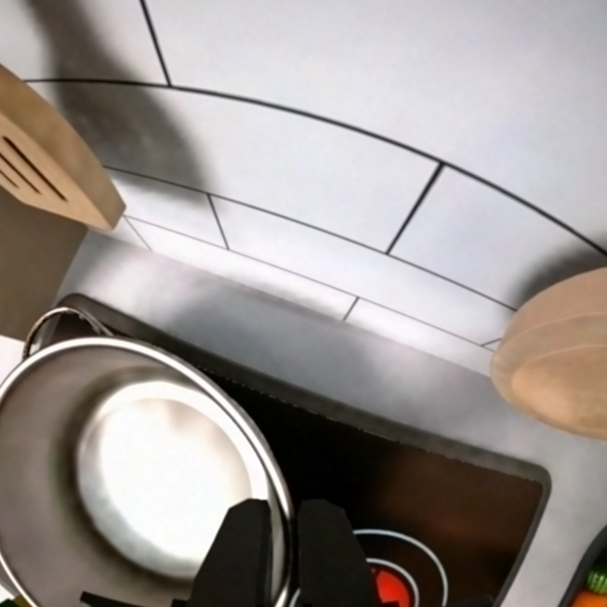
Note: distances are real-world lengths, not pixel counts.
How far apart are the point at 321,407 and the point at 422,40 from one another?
134 mm

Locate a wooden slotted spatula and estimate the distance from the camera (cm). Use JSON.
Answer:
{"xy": [32, 165], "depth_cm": 5.0}

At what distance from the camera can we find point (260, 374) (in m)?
0.147

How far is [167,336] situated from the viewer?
0.149 m

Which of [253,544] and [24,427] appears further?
[24,427]

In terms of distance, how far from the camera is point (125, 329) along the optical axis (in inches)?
5.88

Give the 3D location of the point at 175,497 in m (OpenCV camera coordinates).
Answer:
(-0.054, 0.083, 0.128)

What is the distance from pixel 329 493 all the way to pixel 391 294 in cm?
8.7

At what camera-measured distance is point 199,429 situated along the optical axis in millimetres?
136

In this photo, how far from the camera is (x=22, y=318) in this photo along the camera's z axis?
0.439 feet

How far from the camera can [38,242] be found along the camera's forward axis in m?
0.131

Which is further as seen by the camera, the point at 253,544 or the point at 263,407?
the point at 263,407

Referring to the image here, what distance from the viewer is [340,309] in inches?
5.58

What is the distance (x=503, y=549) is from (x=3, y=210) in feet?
0.896

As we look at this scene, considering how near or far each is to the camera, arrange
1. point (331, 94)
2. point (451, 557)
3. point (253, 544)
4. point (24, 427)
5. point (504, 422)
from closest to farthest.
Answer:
point (331, 94) → point (253, 544) → point (24, 427) → point (451, 557) → point (504, 422)

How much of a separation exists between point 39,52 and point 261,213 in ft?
0.225

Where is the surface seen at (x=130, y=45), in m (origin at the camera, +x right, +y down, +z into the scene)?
(-0.029, -0.044, 0.044)

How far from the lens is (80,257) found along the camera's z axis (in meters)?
0.162
